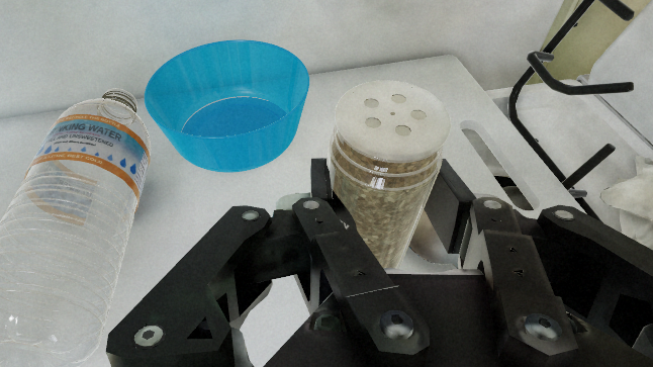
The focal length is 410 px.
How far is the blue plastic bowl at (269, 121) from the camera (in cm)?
31.1
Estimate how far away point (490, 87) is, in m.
0.453
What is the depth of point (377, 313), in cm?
7.8
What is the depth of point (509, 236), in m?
0.103
